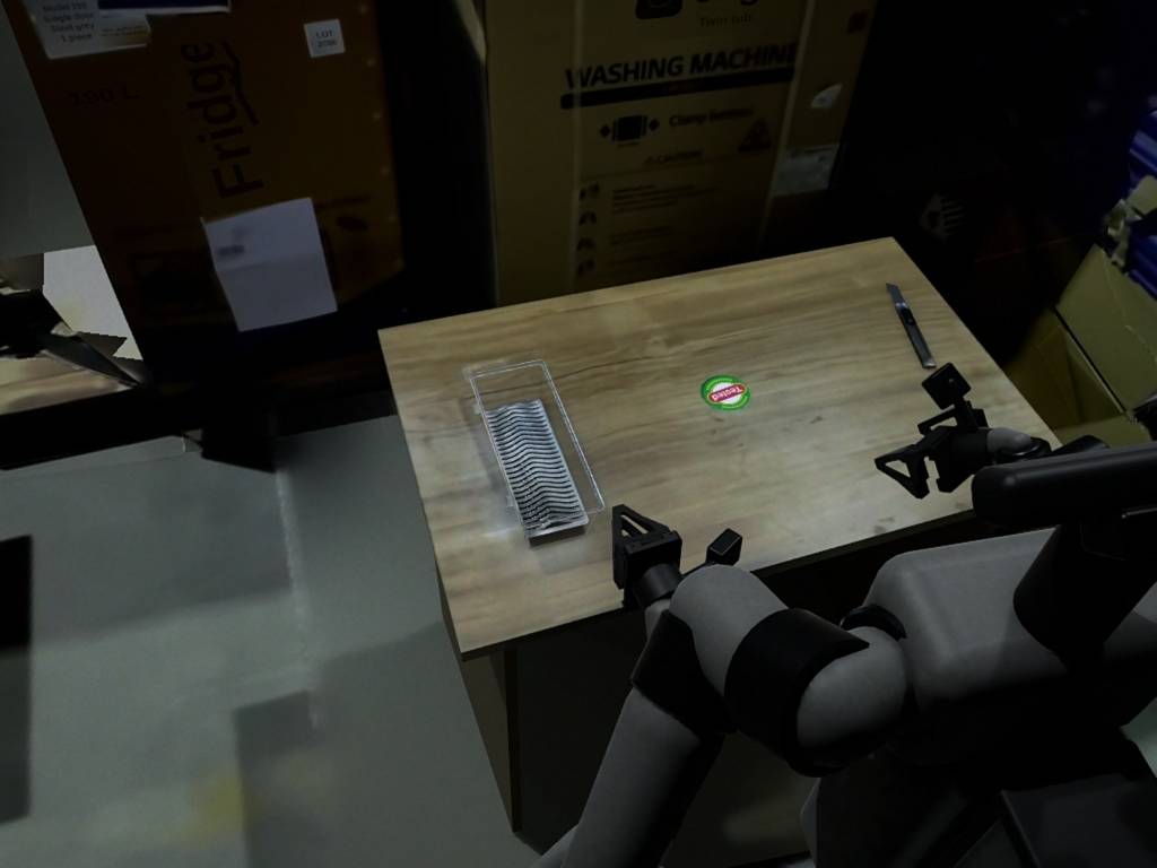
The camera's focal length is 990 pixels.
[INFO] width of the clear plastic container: 0.4 feet
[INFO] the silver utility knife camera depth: 5.1 feet
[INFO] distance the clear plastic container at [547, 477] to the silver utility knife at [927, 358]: 2.2 feet
